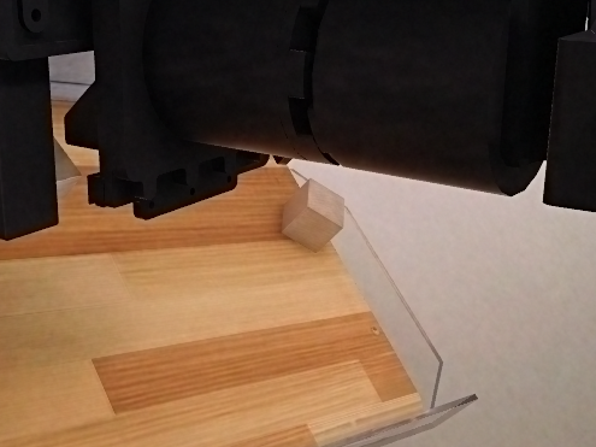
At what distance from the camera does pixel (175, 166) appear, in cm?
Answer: 28.6 cm
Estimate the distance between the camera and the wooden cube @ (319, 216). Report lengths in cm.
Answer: 59.3 cm
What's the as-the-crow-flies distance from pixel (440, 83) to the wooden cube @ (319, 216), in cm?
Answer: 37.7 cm
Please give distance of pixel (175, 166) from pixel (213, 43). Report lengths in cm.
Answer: 4.9 cm
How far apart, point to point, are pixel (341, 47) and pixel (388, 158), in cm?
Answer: 3.0 cm
